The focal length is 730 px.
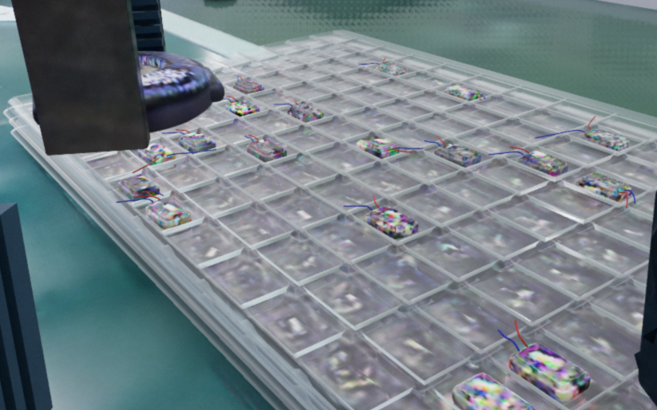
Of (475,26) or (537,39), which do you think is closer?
(537,39)

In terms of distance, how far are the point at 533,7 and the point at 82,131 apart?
0.81 m

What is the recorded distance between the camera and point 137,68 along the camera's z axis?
0.16m

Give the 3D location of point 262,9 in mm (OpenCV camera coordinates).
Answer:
(-85, -252, 937)

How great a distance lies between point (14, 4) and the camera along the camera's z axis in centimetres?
15.2

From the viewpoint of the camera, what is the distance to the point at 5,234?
71mm

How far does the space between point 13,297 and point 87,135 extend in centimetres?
10.1

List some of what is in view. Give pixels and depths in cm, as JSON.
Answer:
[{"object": "small multicoloured block", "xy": [536, 368], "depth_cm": 22.9}]

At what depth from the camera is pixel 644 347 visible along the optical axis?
0.08m

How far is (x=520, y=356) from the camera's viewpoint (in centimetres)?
23.4

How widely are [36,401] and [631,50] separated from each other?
0.72 metres

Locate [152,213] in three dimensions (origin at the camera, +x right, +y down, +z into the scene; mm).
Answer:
(-82, 4, 338)

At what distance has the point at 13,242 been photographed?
0.07 meters

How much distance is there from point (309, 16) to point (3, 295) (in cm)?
85.2

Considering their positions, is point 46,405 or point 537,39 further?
point 537,39

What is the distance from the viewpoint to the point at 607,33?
75.7 centimetres

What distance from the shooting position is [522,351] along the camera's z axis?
0.24 m

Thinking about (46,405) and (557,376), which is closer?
(46,405)
